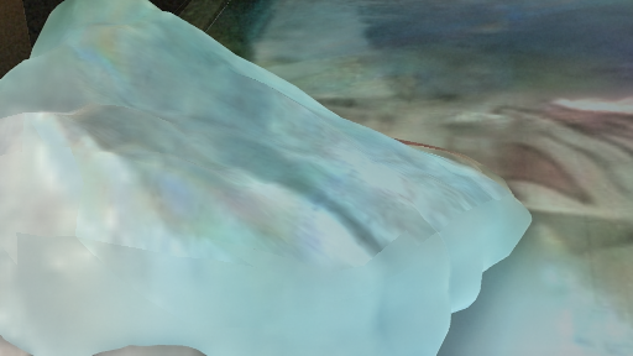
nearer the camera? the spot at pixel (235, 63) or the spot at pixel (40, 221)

Between the spot at pixel (235, 63) and the spot at pixel (40, 221), the one closer to the camera is the spot at pixel (40, 221).

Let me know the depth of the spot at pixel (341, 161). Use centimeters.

The depth of the spot at pixel (341, 161) is 31.0 centimetres.

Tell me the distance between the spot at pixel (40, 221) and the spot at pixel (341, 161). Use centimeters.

Going straight from the spot at pixel (40, 221) to the spot at pixel (341, 161) covers 10.5 centimetres.

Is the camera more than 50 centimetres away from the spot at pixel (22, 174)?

no

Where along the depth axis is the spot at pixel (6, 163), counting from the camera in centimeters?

The scene depth at the spot at pixel (6, 163) is 26.6 centimetres.

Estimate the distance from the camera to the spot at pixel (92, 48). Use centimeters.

Measured from the camera, the spot at pixel (92, 48) is 34.2 centimetres away.

